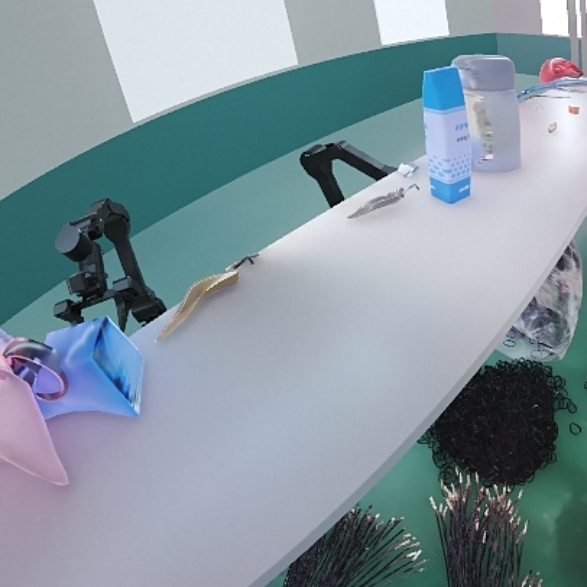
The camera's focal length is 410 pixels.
Distance of pixel (259, 352) from the lens?
around 38.4 cm
hey which is further back, pixel (158, 555) or pixel (538, 255)
pixel (538, 255)
Are the camera and pixel (51, 583) separated by more than 16 cm?
yes
Between pixel (106, 482) and pixel (125, 548), what's the distance?
around 6.8 cm
How far away does pixel (125, 548) sit from the point where this was shot?
around 24.1 cm
distance from camera to pixel (106, 482)?
around 29.3 cm
